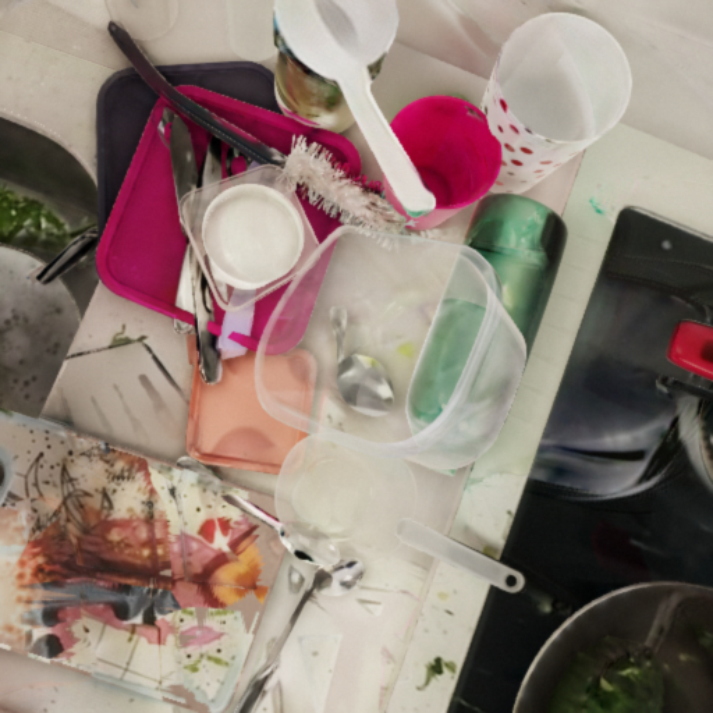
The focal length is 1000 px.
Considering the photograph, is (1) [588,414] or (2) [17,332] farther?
(2) [17,332]

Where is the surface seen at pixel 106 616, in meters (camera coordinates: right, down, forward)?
(-0.178, 0.184, 0.709)

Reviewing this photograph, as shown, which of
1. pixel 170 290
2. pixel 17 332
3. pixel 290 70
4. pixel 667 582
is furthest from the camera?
pixel 17 332

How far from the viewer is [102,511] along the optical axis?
2.362ft

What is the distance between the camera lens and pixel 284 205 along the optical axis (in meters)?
0.71

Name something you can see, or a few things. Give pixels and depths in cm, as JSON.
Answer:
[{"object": "white strainer", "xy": [337, 55], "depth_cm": 67.3}, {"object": "bottle brush", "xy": [337, 197], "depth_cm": 74.9}, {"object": "white round container", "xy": [268, 222], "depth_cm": 70.8}, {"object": "clear plastic tub", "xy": [403, 279], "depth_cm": 74.2}, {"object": "magenta rectangular tray", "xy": [142, 212], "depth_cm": 75.1}, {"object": "dotted cup", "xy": [524, 106], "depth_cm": 78.6}]

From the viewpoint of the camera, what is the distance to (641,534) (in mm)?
748

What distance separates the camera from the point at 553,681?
0.67 m

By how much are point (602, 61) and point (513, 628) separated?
0.41 meters

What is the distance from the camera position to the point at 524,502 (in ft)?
2.44

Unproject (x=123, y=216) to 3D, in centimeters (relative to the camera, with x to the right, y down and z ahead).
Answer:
(-17.5, -10.5, 74.9)

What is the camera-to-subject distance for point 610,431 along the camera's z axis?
2.485ft

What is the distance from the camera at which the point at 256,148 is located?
0.75 meters

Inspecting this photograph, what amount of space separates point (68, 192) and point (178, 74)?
0.20 m

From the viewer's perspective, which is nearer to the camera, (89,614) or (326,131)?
(89,614)

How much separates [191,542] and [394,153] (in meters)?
0.31

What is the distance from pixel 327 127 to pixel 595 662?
1.429 feet

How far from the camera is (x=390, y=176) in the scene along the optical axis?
66.5cm
